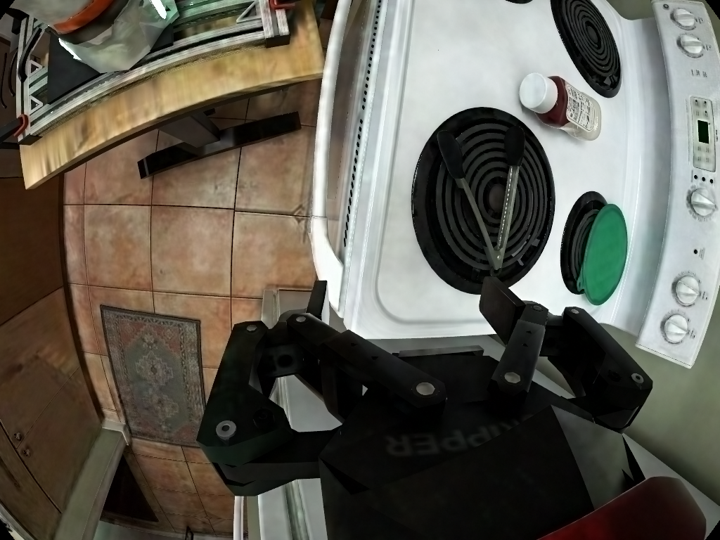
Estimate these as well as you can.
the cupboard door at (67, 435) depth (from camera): 723 millimetres
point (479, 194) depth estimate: 332 millimetres
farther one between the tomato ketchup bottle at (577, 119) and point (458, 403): the tomato ketchup bottle at (577, 119)
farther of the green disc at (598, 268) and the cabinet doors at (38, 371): the cabinet doors
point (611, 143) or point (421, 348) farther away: point (421, 348)
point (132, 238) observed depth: 969 millimetres
